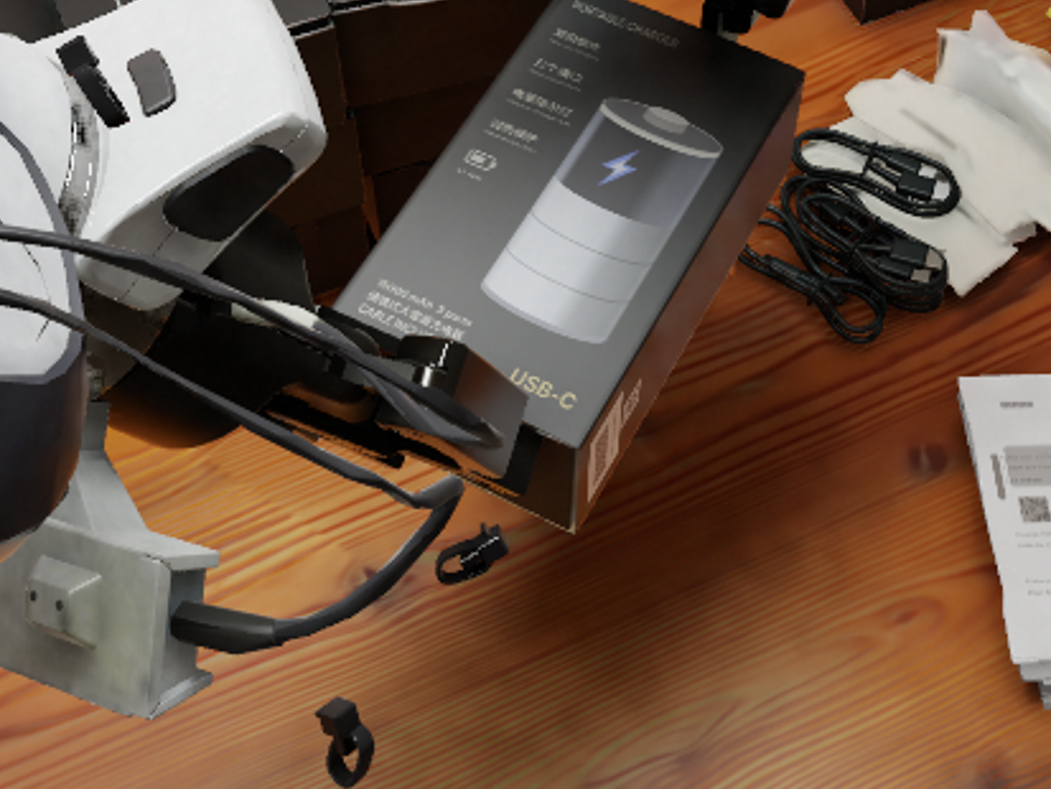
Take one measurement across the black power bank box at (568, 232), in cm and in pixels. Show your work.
True span: about 11.2 cm
Endpoints: (440, 157), (704, 312)
Apparent span = sqrt((704 - 440)^2 + (312 - 157)^2) = 306 px
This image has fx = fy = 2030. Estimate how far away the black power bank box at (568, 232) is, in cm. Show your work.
Distance from the camera = focal length * true span / apparent span = 2030 * 11.2 / 306 = 74.3 cm
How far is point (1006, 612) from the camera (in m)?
0.806
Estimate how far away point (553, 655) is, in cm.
82.4
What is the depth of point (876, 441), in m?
0.886
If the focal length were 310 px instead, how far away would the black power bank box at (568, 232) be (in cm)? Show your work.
Distance from the camera = focal length * true span / apparent span = 310 * 11.2 / 306 = 11.3 cm
